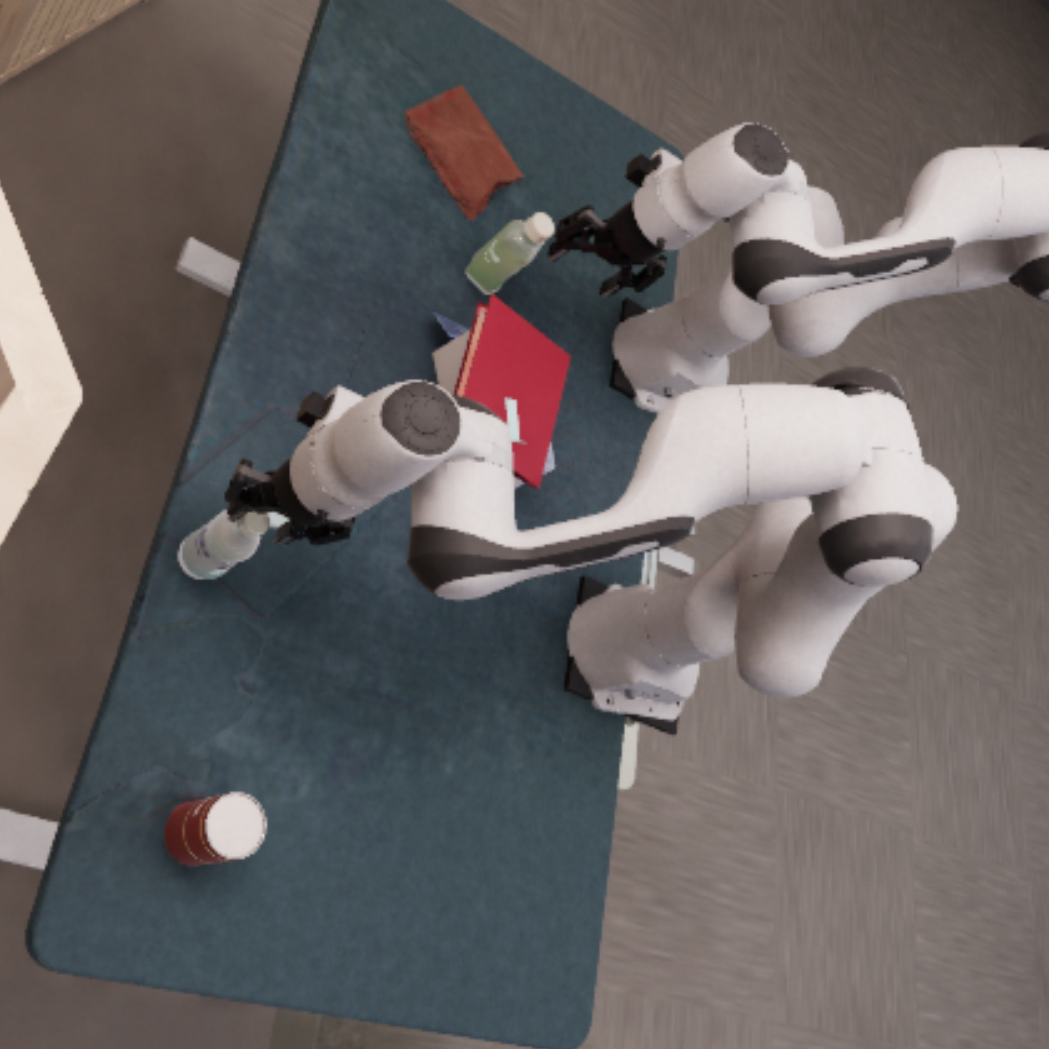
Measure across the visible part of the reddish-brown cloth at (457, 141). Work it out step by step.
Physical span ≈ 17.3 cm
Edge pixels: (429, 100), (493, 194)
Apparent span = √((493 - 429)² + (194 - 100)²) = 114 px
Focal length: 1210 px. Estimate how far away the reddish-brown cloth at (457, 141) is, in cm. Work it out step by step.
Distance = focal length · physical span / apparent span = 1210 · 17.3 / 114 = 183.6 cm
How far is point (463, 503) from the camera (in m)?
1.080
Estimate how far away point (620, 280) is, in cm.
159.5
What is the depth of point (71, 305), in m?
2.227
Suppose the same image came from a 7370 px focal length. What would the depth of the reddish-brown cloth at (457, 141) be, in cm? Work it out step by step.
Distance = focal length · physical span / apparent span = 7370 · 17.3 / 114 = 1118.4 cm
